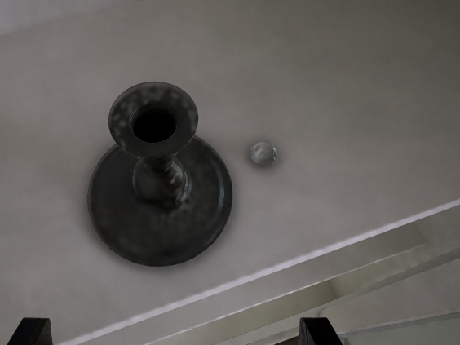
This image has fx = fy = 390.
> How much is the width of the candlestick?
9.3 cm
> Please tell me the depth of the candlestick as seen from the camera.
19.8 cm
> What's the straight distance from the glass pebble near <263, 153> over to the candlestick near <161, 162>?
9.6 cm
